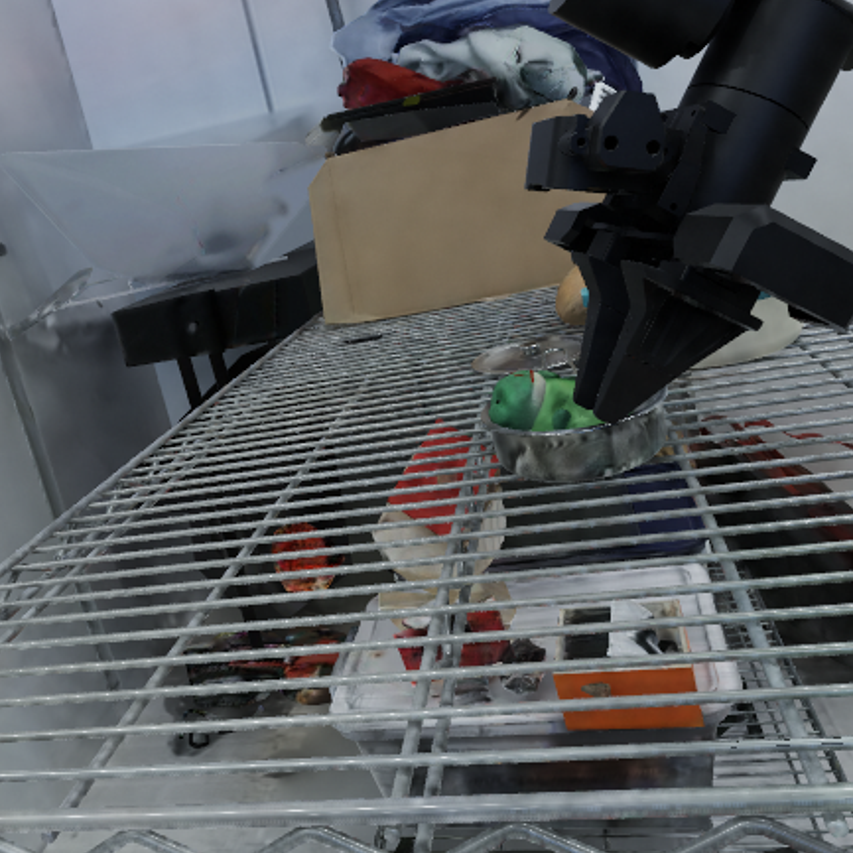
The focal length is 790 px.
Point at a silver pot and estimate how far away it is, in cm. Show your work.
Position in the image: (576, 463)
Opposite edges: (494, 445), (667, 430)
Apparent span = sqrt((667 - 494)^2 + (445 - 430)^2) = 174 px
Actual span ≈ 8.8 cm
Depth = focal length * actual span / apparent span = 790 * 8.8 / 174 = 40.0 cm
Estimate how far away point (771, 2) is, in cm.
34.0
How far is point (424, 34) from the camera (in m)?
1.328
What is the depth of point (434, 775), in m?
0.262
